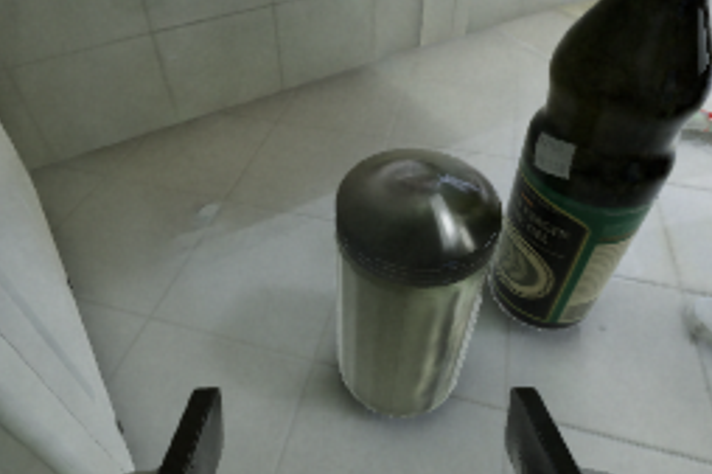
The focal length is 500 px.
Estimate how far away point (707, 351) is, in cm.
29.4
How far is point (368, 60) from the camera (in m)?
0.55
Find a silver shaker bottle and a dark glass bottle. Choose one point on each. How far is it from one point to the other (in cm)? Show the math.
Silver shaker bottle: at (410, 371), depth ≈ 23.0 cm
Dark glass bottle: at (564, 180), depth ≈ 22.8 cm
Difference across the image ≈ 11.3 cm
Depth difference = 23.0 - 22.8 = 0.2 cm
Total distance = √(difference across the image² + depth difference²) = √(11.3² + 0.2²) = 11.3 cm
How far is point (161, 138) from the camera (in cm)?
45.4
